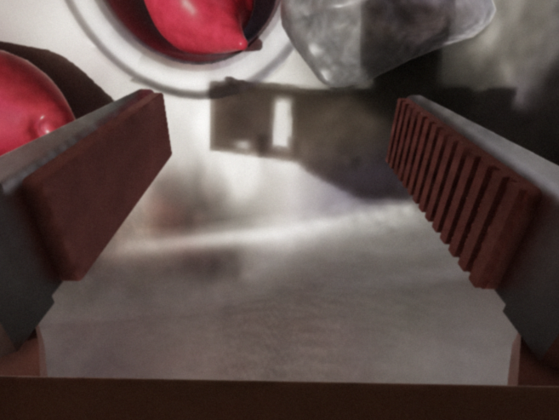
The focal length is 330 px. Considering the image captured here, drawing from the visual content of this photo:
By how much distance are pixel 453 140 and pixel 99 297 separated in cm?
18.1

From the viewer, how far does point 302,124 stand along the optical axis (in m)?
0.154

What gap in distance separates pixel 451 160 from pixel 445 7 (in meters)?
0.077

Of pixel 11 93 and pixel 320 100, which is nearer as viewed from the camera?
pixel 11 93

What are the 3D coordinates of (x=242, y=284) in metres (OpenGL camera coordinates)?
(-0.019, -0.038, -0.171)

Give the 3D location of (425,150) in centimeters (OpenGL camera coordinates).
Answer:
(3.4, 1.4, -7.6)

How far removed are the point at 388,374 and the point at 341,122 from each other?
4.17 inches

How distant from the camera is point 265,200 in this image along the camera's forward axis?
17.0 cm

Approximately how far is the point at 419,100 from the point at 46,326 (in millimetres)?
195

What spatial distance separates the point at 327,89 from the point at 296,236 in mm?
74

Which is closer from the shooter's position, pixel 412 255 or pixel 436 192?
pixel 436 192

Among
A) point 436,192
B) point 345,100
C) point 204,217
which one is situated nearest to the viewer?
point 436,192

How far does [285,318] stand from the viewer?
0.501ft

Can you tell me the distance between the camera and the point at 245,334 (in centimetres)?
14.8

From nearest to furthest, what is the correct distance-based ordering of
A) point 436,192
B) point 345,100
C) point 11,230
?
1. point 11,230
2. point 436,192
3. point 345,100

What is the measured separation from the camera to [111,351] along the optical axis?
0.490 feet

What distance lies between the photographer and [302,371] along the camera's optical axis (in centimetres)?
12.9

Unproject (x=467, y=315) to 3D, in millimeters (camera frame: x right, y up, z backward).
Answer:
(76, -43, -136)

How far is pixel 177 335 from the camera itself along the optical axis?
0.502ft

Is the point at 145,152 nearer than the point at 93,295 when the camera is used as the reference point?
Yes

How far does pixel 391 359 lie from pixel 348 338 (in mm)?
18

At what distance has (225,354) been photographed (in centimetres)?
14.1

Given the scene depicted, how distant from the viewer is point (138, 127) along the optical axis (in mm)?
77
